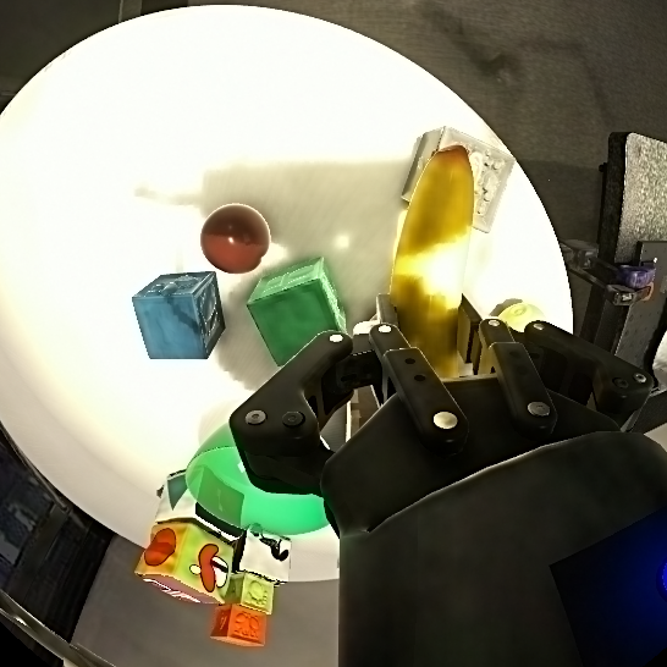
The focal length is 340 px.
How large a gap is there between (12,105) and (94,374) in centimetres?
32.0

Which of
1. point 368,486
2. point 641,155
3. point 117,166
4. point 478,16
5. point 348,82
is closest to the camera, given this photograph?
point 368,486

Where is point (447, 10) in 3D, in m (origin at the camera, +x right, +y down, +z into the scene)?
(0.453, -1.261, 0.818)

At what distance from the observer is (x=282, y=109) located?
204mm

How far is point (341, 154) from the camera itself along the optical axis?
8.69 inches

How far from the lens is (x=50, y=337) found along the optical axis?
11.95 inches

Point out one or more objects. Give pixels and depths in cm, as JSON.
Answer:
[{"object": "dark red fruit", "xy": [231, 229], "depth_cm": 20.2}, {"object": "yellow banana", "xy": [434, 196], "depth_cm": 13.0}, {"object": "red-orange block", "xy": [227, 627], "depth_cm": 31.2}, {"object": "large picture block", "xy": [170, 562], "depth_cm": 26.4}, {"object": "blue block", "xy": [192, 331], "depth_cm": 23.5}]

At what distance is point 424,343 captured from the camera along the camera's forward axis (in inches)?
5.71

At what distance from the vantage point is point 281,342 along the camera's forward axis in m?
0.237

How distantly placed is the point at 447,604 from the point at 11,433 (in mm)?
754

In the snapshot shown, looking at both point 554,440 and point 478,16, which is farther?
point 478,16

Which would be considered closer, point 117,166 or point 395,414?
point 395,414

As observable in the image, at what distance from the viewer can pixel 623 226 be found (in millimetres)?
305

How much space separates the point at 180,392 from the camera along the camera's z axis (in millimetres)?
329

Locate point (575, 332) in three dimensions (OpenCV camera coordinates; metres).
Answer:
(1.345, 0.048, 1.532)

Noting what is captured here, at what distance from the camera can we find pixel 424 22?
0.856m

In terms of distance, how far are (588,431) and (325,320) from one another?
0.586 ft

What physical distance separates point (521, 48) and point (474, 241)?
4.678 feet
